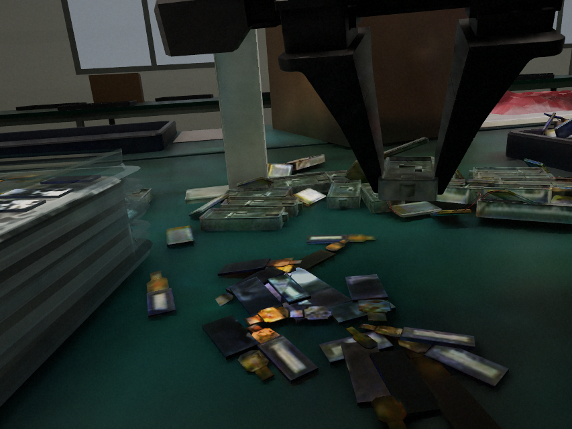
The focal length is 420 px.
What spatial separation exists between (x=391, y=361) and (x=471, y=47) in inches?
4.29

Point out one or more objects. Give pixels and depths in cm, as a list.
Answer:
- paper sheet (196, 135): 89.7 cm
- translucent case (414, 184): 17.9 cm
- small flat electronic component (342, 310): 18.7 cm

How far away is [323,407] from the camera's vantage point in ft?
0.445

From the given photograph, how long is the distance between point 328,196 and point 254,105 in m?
0.110

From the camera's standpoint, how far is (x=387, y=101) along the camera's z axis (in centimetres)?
63.2

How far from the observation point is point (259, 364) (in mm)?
157

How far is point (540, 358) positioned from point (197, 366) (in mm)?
126

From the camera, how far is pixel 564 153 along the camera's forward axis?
1.342 ft

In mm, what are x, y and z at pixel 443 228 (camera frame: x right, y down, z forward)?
(106, 9, 282)

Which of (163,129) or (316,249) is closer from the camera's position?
(316,249)

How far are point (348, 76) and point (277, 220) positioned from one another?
0.517 ft

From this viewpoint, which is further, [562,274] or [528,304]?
[562,274]

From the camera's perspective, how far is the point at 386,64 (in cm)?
61.5

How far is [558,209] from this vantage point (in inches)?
10.17

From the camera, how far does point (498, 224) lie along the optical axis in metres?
0.281

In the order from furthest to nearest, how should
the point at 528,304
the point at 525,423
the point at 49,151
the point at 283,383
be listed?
the point at 49,151 → the point at 528,304 → the point at 283,383 → the point at 525,423

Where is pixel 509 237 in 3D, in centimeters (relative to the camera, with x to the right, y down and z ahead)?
(13.9, 1.4, 25.9)

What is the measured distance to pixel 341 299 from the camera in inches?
7.73
